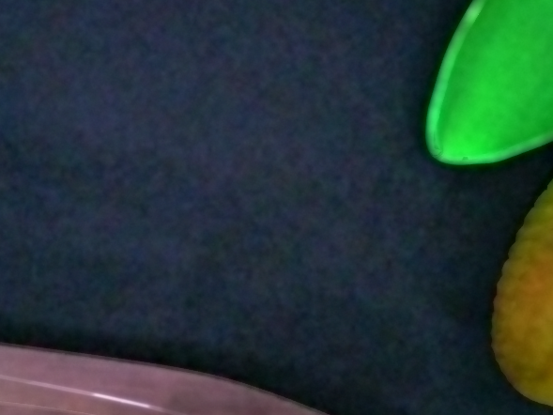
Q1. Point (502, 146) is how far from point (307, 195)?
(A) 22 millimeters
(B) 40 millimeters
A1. B

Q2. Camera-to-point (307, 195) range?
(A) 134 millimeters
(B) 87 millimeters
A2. A

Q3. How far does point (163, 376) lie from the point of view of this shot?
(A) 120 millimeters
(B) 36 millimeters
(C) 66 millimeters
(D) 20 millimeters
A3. A

